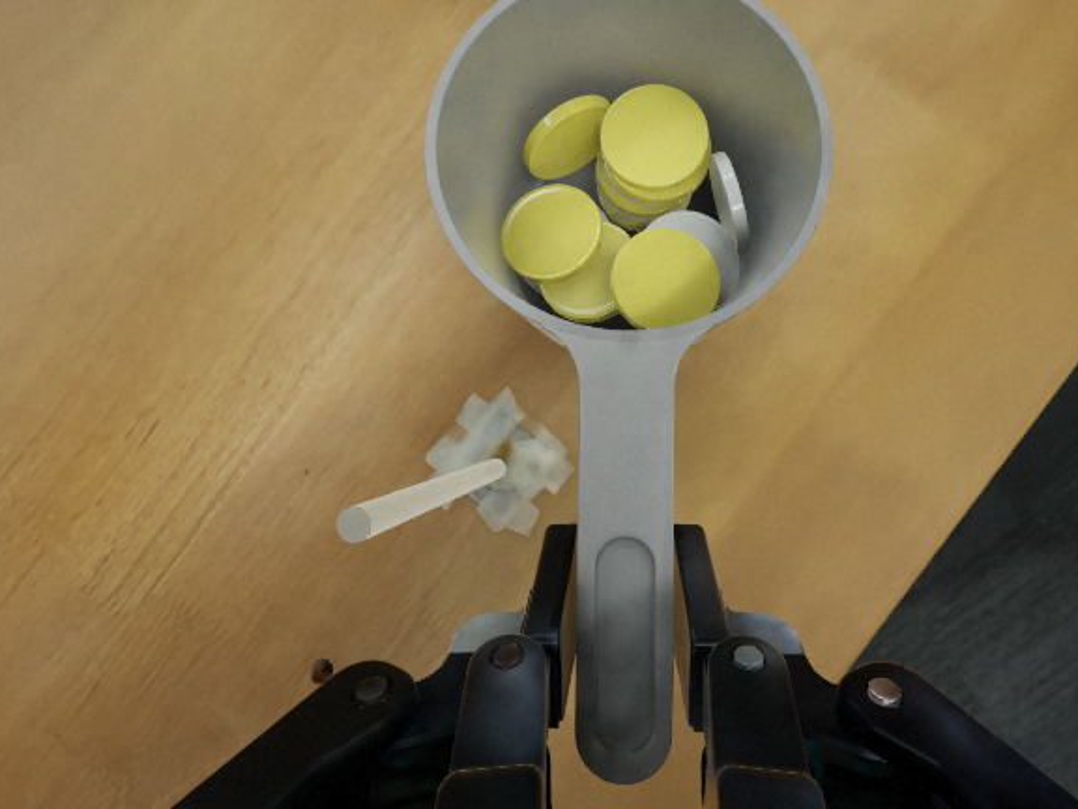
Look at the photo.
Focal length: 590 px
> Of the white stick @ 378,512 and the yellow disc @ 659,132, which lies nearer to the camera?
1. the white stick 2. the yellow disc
1.
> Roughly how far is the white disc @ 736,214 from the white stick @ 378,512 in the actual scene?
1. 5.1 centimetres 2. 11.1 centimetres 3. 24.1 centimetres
2.
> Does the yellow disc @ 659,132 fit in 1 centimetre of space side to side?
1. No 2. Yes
1.
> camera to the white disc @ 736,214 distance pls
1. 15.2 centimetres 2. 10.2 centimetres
1.
